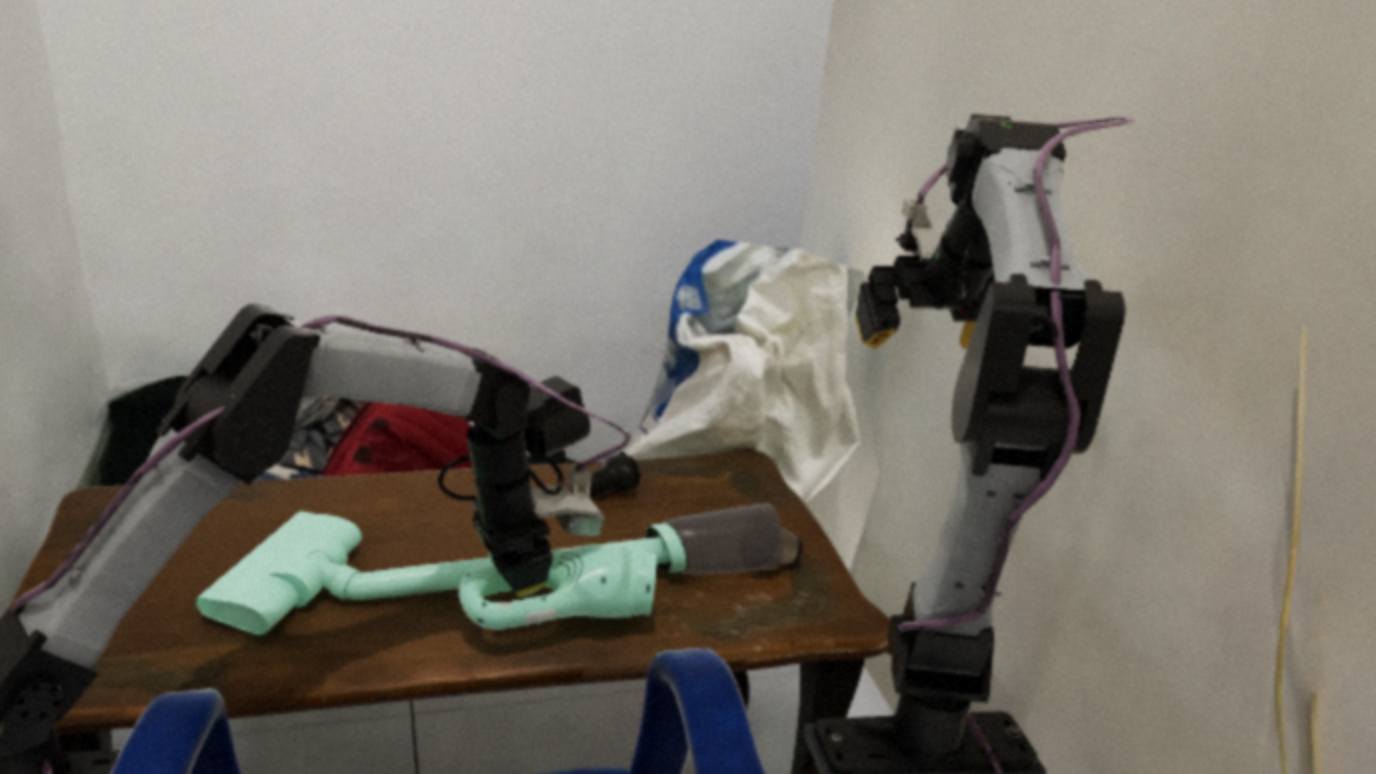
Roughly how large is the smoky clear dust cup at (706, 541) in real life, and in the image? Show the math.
Physical size ~ 14.2 cm
Edges: (666, 545), (783, 535)
Size in pixels = sqrt((783 - 666)**2 + (545 - 535)**2) = 117 px
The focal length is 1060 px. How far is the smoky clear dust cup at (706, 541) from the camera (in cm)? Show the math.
Depth = focal length * physical size / size in pixels = 1060 * 14.2 / 117 = 128.6 cm
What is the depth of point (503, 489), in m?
1.084
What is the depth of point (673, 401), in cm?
168.9
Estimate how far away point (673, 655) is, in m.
0.822
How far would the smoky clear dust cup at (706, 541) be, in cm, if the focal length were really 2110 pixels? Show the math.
Depth = focal length * physical size / size in pixels = 2110 * 14.2 / 117 = 256.1 cm
